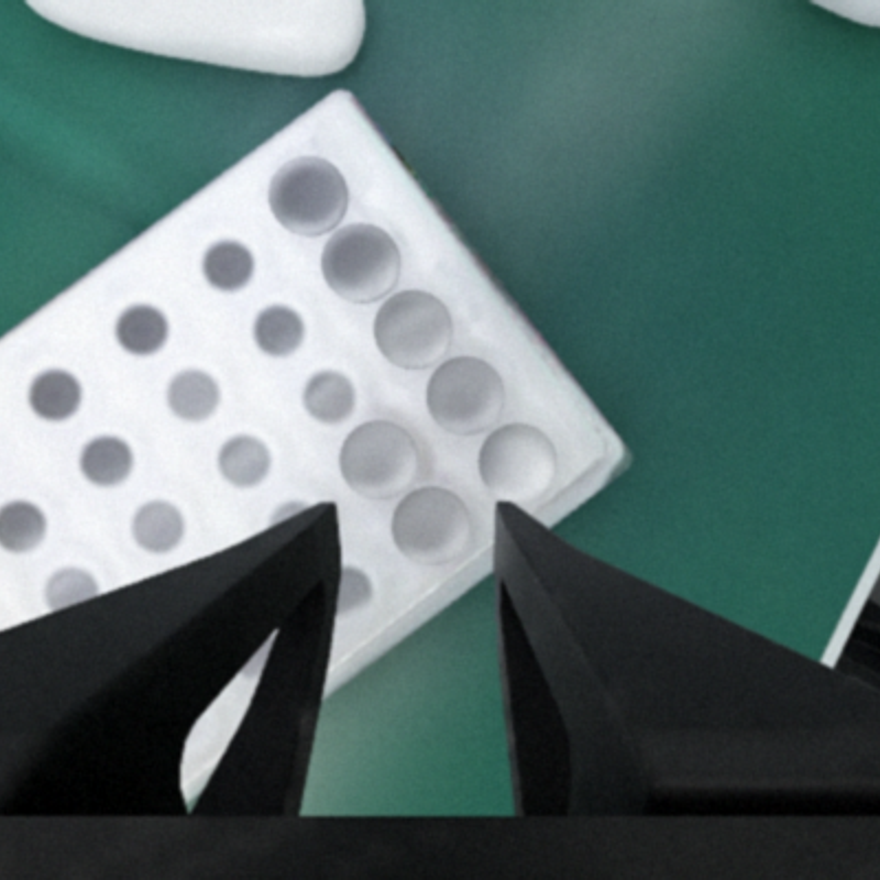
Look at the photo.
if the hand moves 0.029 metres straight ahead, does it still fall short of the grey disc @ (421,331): Yes.
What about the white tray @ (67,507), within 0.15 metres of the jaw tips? Yes.
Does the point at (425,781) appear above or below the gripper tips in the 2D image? The point at (425,781) appears below the gripper tips in the 2D image.
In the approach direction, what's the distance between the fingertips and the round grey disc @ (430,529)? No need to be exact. Approximately 0.04 metres.
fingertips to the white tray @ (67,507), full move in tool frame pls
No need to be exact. The hand-frame displacement from the fingertips to the white tray @ (67,507) is 0.09 metres to the left, 0.02 metres down and 0.04 metres forward.
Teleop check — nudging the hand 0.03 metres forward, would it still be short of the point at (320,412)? Yes.
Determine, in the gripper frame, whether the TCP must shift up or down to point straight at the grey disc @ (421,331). In gripper coordinates, pointing straight at the grey disc @ (421,331) requires the gripper to move up.
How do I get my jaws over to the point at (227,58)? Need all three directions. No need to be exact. 0.06 metres to the left, 0.08 metres up and 0.12 metres forward, gripper frame.
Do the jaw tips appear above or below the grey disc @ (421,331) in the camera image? The jaw tips appear below the grey disc @ (421,331) in the camera image.
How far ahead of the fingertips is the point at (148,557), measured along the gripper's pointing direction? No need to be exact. 0.04 metres from the fingertips.
